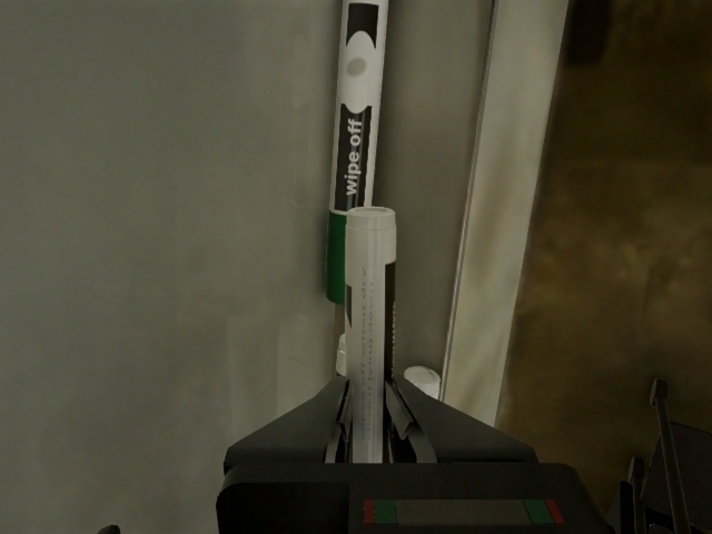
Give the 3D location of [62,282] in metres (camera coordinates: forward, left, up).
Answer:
(0.104, 0.065, -0.003)

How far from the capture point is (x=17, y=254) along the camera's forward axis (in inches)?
3.73

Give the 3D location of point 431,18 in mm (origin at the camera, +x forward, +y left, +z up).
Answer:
(172, -28, 91)

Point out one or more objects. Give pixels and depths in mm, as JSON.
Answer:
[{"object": "green marker", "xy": [349, 102], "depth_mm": 176}]

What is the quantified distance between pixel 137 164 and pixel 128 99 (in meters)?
0.015

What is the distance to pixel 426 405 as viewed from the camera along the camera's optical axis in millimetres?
126

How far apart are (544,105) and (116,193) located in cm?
84.0

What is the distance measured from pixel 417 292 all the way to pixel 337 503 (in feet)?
0.396

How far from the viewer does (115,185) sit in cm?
11.1

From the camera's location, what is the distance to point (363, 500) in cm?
8.3

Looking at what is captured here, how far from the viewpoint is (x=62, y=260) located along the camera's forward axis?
0.103m

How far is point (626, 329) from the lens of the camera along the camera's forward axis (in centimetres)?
89.9

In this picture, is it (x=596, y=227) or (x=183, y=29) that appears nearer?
(x=183, y=29)

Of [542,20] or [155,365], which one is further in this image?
[542,20]

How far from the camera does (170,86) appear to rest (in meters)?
0.119

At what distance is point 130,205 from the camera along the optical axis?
0.115 metres

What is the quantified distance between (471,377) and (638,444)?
1.649ft

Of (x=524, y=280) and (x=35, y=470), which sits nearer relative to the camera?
(x=35, y=470)
